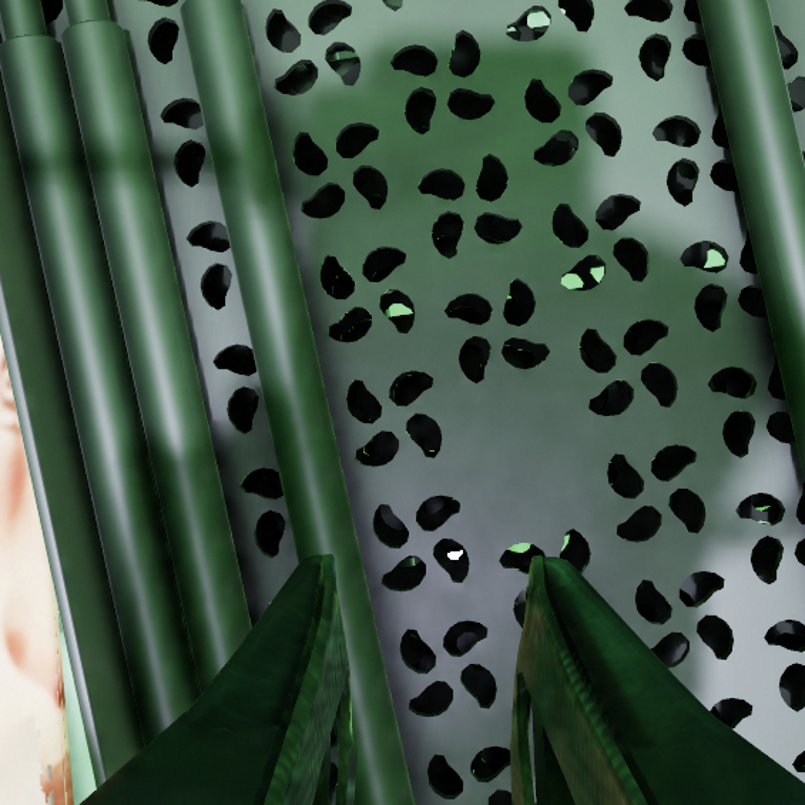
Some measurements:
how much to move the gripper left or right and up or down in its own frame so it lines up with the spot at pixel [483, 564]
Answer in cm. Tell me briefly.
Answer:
The gripper should go 1.4 cm right and 5.2 cm down.
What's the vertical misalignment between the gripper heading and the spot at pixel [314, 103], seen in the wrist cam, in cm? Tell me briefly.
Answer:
Looks like 2.4 cm up.
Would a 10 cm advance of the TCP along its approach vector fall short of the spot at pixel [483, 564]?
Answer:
No.
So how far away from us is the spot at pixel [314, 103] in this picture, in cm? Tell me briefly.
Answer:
The spot at pixel [314, 103] sits about 19.4 cm away.
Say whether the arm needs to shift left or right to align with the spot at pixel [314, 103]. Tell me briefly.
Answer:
It's left for the spot at pixel [314, 103].
